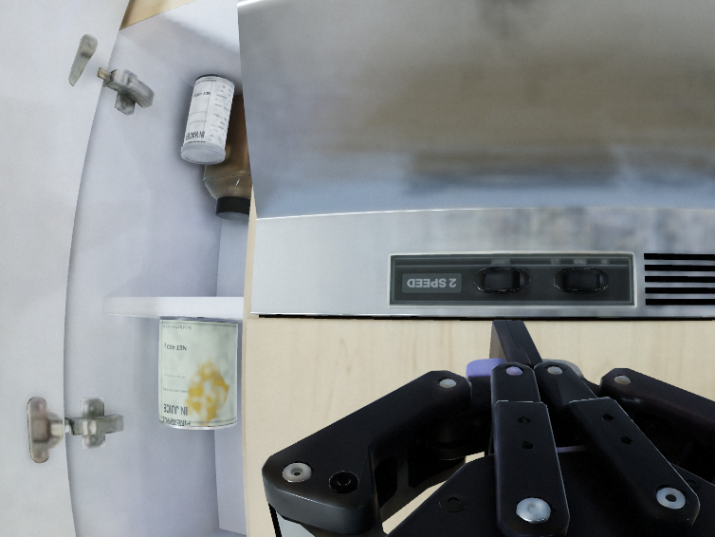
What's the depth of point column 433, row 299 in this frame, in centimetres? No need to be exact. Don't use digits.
Twenty-eight centimetres
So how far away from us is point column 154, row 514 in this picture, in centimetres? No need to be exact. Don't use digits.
Fifty centimetres
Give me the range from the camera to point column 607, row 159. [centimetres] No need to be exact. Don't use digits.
Twenty-two centimetres
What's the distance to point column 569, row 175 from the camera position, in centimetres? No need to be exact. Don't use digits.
Twenty-four centimetres
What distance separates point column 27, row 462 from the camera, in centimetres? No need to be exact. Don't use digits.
Thirty-five centimetres
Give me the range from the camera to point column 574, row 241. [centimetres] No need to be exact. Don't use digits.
Twenty-six centimetres
